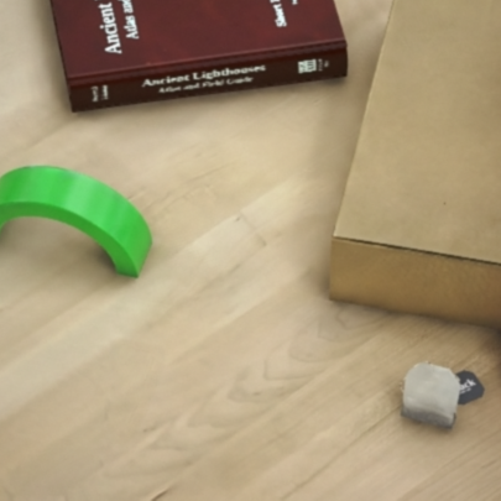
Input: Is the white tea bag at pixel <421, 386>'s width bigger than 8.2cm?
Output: no
